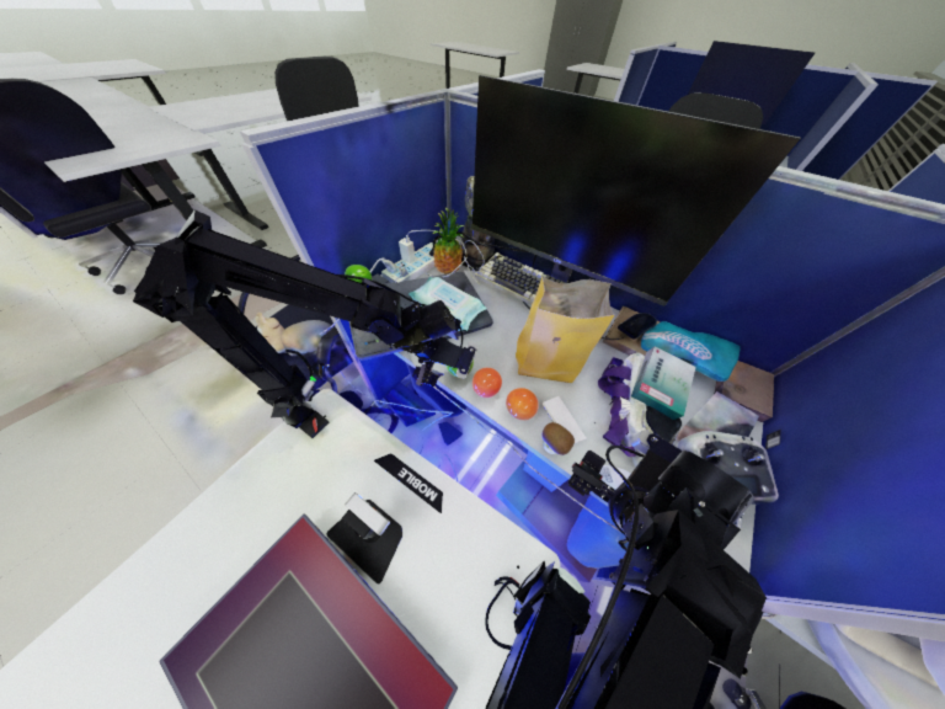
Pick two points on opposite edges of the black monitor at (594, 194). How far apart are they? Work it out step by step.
True span ≈ 60.6 cm
Opposite edges: (475, 171), (733, 221)
Span in pixels = √((733 - 475)² + (221 - 171)²) = 263 px
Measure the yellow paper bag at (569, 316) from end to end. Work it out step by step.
True span ≈ 27.2 cm
Opposite edges: (546, 379), (584, 279)
Span in pixels = √((584 - 546)² + (379 - 279)²) = 107 px
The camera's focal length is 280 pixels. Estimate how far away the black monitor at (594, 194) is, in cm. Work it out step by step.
Depth = focal length × true span / span in pixels = 280 × 60.6 / 263 = 64.5 cm
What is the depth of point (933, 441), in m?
0.390
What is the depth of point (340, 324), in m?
0.965
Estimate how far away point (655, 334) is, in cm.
80.8
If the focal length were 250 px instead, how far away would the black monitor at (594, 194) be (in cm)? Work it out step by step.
Depth = focal length × true span / span in pixels = 250 × 60.6 / 263 = 57.6 cm
